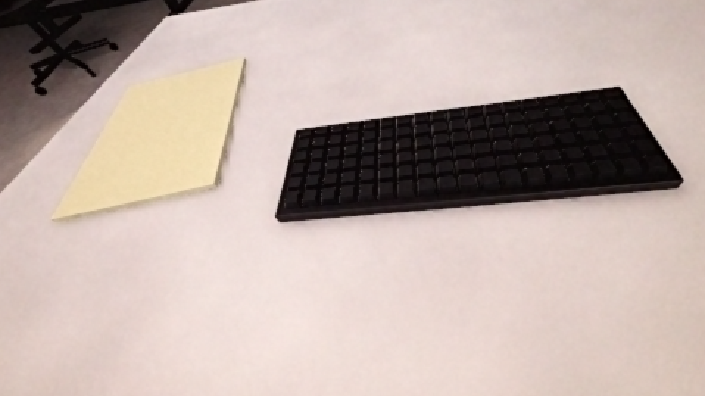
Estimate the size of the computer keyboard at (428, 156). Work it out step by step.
True size ≈ 34.9 cm
Opposite edges: (287, 168), (654, 137)
Apparent size = √((654 − 287)² + (168 − 137)²) = 368 px
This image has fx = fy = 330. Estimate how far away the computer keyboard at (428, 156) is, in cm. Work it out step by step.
Distance from the camera = focal length × true size / apparent size = 330 × 34.9 / 368 = 31.3 cm
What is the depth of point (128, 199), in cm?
39.4
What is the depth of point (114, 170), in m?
0.434
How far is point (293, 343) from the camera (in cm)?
26.4
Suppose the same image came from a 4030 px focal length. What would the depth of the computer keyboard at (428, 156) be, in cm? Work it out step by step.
Distance from the camera = focal length × true size / apparent size = 4030 × 34.9 / 368 = 382.2 cm
